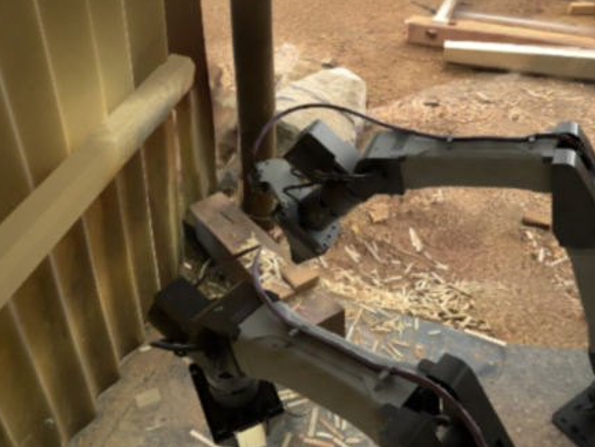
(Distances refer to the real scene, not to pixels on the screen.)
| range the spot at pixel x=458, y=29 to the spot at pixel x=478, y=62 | 18.7 centimetres |
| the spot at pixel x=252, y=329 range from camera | 57.1 centimetres |
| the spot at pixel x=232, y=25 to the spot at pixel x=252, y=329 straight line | 62.2 centimetres |
